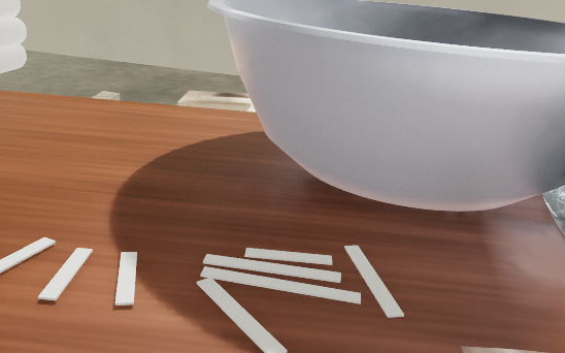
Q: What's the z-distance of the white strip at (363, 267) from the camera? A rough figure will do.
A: Depth: 29 cm.
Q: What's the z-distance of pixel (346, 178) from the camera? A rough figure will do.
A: Pixel (346, 178) sits about 36 cm away.
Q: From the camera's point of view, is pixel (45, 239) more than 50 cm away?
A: no
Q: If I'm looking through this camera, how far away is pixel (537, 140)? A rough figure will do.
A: The camera is 31 cm from pixel (537, 140).
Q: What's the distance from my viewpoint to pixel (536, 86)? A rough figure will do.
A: 28 cm from the camera.
